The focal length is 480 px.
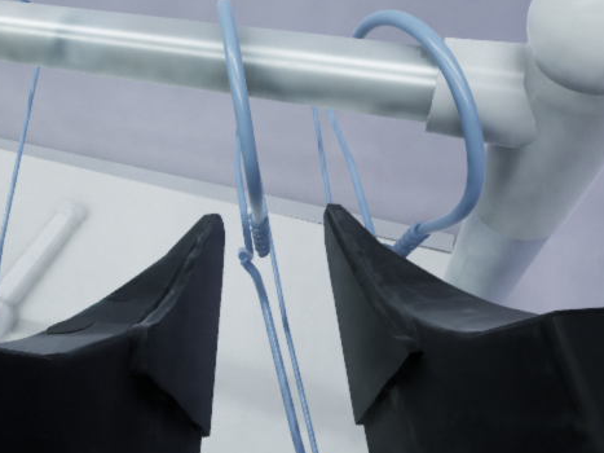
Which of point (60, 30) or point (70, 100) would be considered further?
point (70, 100)

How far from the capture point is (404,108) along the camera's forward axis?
0.101 m

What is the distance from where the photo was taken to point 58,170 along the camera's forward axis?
74.0 centimetres

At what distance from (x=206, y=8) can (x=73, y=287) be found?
1.349 feet

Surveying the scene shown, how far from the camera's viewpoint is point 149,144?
67.2cm

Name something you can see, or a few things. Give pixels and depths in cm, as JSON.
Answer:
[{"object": "blue hanger", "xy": [241, 141], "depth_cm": 10.2}]

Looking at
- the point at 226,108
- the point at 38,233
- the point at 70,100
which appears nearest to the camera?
the point at 226,108

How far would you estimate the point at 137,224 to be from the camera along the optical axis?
684 mm

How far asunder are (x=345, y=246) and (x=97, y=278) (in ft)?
1.969

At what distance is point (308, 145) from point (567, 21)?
50.6 cm

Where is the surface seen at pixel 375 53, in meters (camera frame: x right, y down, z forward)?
(0.015, -0.035, 0.099)

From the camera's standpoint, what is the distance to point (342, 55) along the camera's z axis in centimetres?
9.9

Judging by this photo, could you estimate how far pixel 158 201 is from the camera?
703 mm

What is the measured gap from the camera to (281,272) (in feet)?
2.096

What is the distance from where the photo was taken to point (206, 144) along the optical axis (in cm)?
63.3

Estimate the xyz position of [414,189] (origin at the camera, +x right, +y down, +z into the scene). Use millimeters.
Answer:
(136, -45, 597)

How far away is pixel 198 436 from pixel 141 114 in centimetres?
56.4

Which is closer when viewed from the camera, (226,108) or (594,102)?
(594,102)
